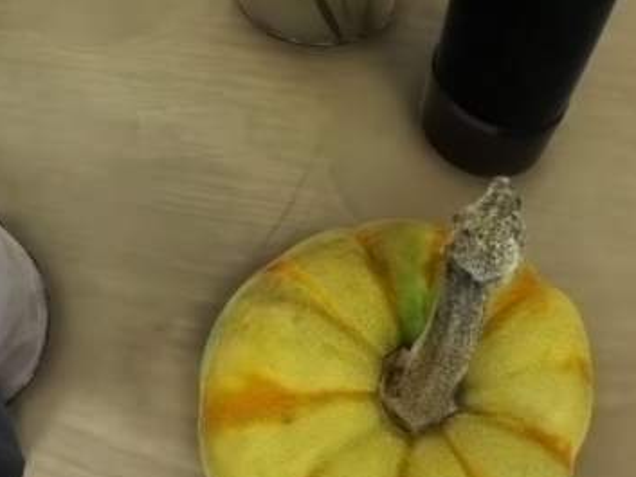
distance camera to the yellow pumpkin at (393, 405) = 174 mm
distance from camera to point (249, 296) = 193 mm
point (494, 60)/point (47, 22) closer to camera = point (494, 60)
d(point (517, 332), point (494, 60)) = 103 mm
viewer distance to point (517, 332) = 180 mm
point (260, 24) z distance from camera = 321 mm
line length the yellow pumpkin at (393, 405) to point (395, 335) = 21 mm
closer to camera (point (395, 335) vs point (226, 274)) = point (395, 335)
